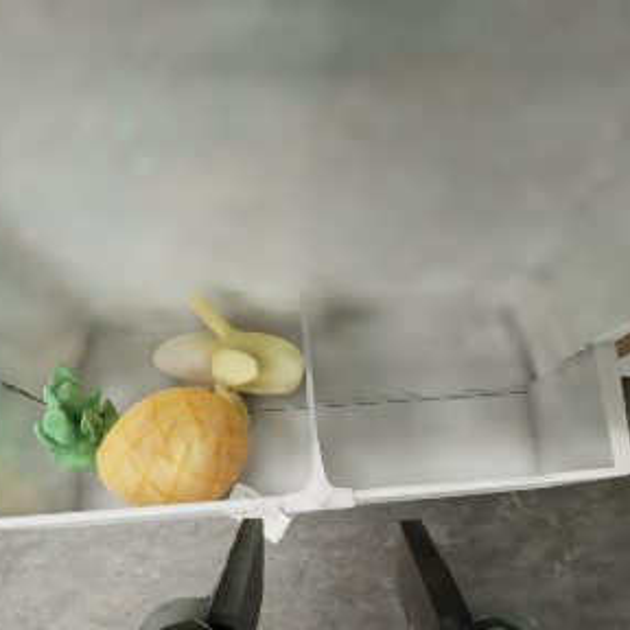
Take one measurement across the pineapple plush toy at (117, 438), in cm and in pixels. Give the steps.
True size ≈ 14.2 cm
Endpoints: (35, 423), (244, 461)
Size in the image = √((244 - 35)² + (461 - 423)²) = 212 px
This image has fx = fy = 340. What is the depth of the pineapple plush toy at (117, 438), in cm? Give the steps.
Depth = focal length · true size / size in the image = 340 · 14.2 / 212 = 22.8 cm
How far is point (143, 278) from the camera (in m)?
0.28
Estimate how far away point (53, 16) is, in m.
0.14
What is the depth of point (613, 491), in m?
1.06
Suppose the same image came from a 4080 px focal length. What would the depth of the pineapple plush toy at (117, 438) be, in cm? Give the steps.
Depth = focal length · true size / size in the image = 4080 · 14.2 / 212 = 273.3 cm
